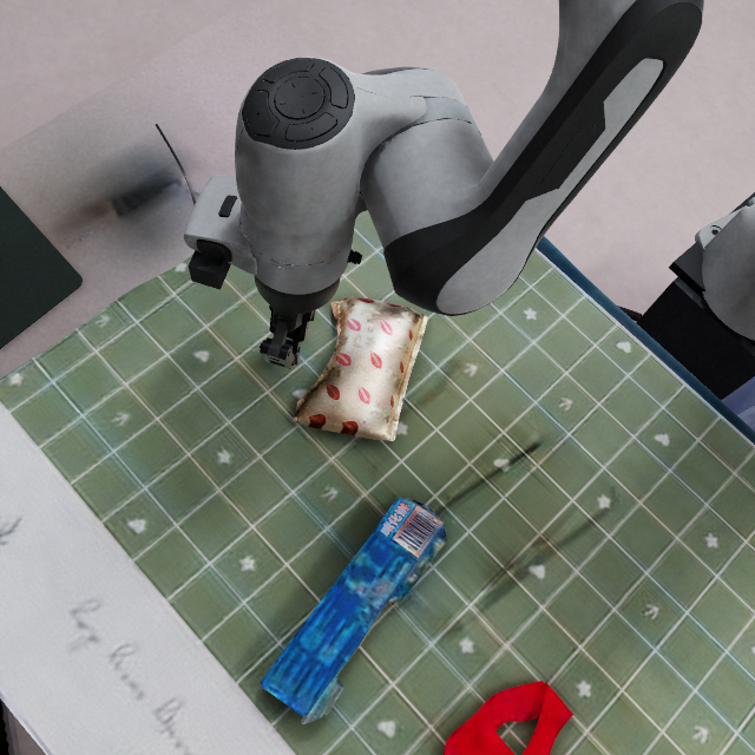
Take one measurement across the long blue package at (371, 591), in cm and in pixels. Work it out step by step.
Actual size ≈ 20.9 cm
Edge pixels: (288, 705), (431, 510)
Size in pixels = √((431 - 288)² + (705 - 510)²) = 242 px
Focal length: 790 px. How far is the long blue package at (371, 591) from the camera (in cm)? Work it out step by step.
Depth = focal length × actual size / size in pixels = 790 × 20.9 / 242 = 68.2 cm
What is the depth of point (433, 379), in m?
0.830
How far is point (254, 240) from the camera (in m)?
0.586
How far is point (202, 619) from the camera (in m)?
0.714
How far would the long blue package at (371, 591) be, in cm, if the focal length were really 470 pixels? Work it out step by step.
Depth = focal length × actual size / size in pixels = 470 × 20.9 / 242 = 40.6 cm
